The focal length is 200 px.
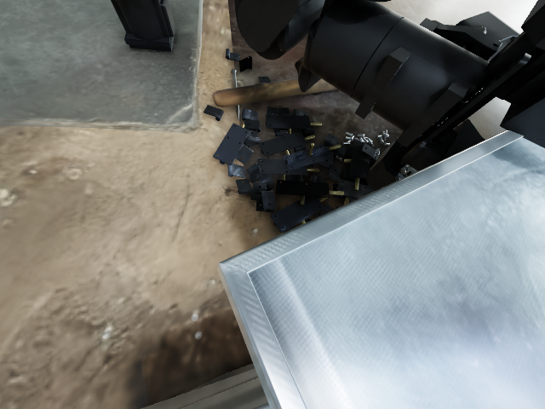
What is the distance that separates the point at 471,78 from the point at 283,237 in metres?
0.154

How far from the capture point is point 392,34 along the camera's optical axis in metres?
0.131

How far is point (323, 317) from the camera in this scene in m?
0.093

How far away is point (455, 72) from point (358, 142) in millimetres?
215

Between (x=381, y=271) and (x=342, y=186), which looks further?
(x=342, y=186)

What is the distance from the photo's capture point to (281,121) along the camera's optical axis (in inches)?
12.86

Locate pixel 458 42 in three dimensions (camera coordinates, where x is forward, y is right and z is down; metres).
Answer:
(0.137, 0.128, -0.112)

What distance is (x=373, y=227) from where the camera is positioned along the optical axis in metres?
0.112

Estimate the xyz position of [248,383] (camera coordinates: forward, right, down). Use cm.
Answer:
(15.4, -1.9, 13.9)

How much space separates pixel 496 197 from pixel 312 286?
5.43 inches

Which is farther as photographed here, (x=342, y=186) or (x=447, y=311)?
(x=342, y=186)

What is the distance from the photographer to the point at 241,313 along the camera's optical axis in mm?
64

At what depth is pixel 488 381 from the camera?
91 mm

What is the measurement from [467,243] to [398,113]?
98 millimetres

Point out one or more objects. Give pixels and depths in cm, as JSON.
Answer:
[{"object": "rectangular metal plate", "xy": [295, 213], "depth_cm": 27.4}, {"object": "black metal hardware", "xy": [316, 189], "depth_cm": 28.2}]

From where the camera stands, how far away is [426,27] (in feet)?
0.457

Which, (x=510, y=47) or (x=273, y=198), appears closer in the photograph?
(x=510, y=47)

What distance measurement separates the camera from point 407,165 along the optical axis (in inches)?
13.53
